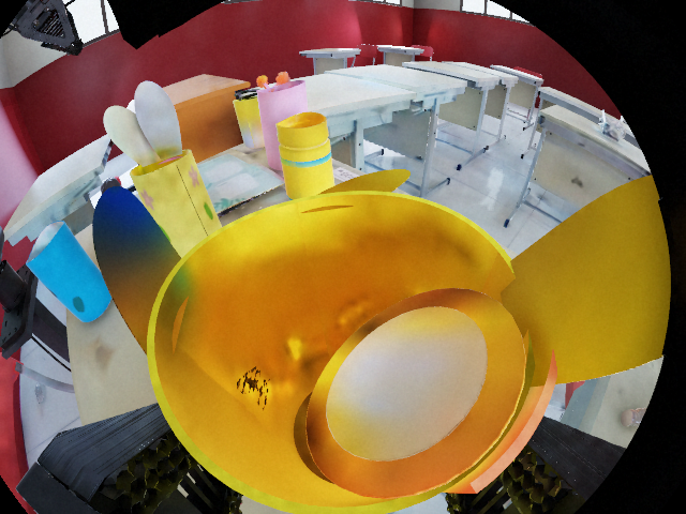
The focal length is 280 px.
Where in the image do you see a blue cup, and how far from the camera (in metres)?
(71, 287), 0.200 metres

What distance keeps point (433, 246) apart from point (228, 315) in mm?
56

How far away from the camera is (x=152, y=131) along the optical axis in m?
0.190

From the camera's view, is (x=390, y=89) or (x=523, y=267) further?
(x=390, y=89)

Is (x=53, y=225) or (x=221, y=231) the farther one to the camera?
(x=53, y=225)

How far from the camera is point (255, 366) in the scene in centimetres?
8.7

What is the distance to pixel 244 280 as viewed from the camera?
0.071 m

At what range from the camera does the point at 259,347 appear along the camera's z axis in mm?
88

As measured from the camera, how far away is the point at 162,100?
0.551 feet

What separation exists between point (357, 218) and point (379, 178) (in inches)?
0.50

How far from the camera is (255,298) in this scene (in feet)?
0.255

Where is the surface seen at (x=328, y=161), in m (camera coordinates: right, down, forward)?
(-0.018, -0.121, 0.340)

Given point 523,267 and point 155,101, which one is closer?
point 523,267

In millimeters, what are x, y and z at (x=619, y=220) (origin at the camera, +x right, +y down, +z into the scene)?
(28, -4, 19)

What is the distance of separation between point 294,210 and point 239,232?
1.5 cm

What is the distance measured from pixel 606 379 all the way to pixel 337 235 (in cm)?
33.0

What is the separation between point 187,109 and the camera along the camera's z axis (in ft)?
3.051

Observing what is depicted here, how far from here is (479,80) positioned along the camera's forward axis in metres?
1.388

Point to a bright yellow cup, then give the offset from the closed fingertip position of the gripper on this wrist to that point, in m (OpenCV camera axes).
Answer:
(336,307), offset (-0.005, -0.025, 0.006)
